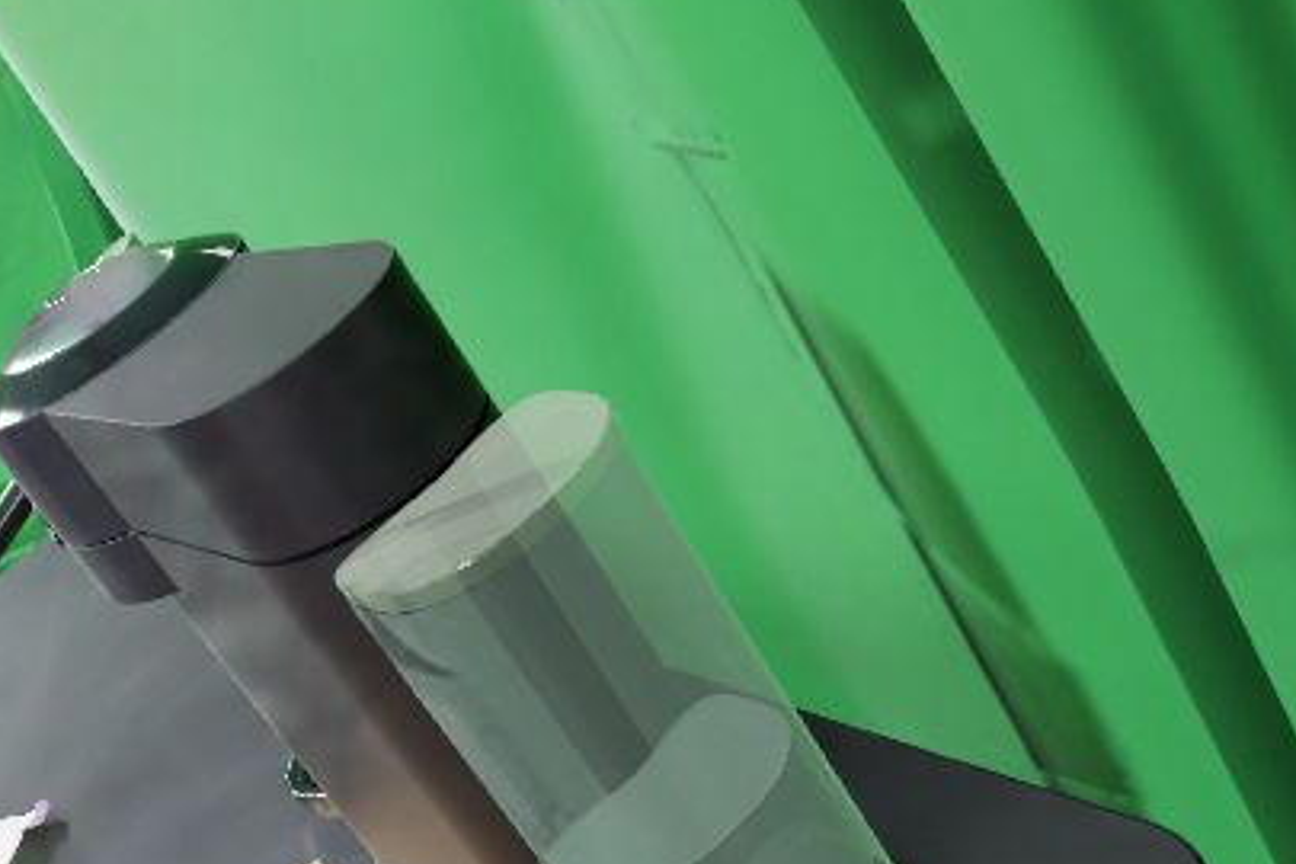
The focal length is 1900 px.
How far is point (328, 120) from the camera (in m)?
1.044
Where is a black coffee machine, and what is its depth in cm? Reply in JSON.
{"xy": [171, 392], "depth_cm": 66.0}
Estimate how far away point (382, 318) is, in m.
0.616
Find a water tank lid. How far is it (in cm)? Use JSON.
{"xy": [433, 555], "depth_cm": 58.4}
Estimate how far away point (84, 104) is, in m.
1.419
